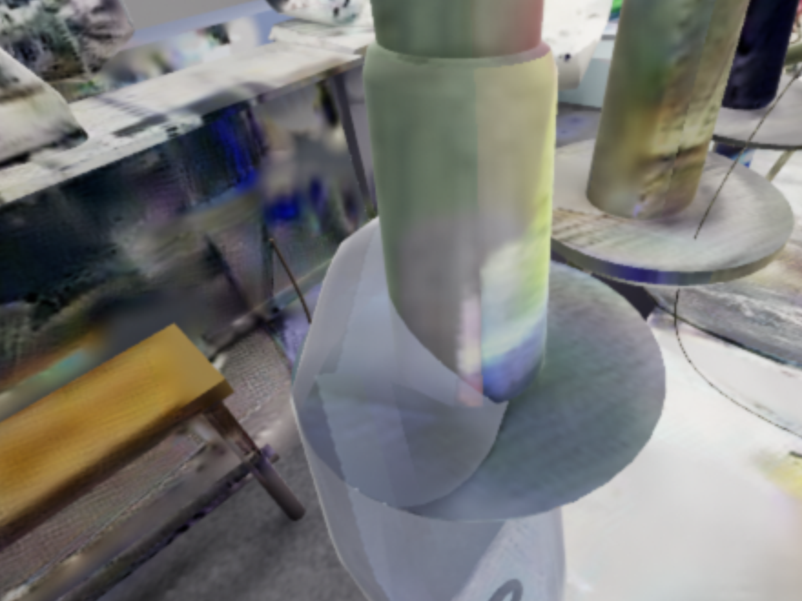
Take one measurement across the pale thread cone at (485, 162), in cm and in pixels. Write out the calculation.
Physical size ≈ 4.1 cm
Endpoints: (371, 164), (553, 161)
Size in pixels = √((553 - 371)² + (164 - 161)²) = 182 px
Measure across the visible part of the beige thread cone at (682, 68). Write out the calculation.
Physical size ≈ 4.8 cm
Endpoints: (612, 49), (726, 80)
Size in pixels = √((726 - 612)² + (80 - 49)²) = 118 px
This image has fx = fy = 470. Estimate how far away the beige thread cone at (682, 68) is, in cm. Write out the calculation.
Distance = focal length · physical size / size in pixels = 470 · 4.8 / 118 = 19.1 cm
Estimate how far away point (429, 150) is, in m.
0.10
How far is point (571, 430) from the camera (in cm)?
15.0
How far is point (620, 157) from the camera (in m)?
0.21
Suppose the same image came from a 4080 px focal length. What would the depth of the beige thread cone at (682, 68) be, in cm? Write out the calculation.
Distance = focal length · physical size / size in pixels = 4080 · 4.8 / 118 = 166.0 cm
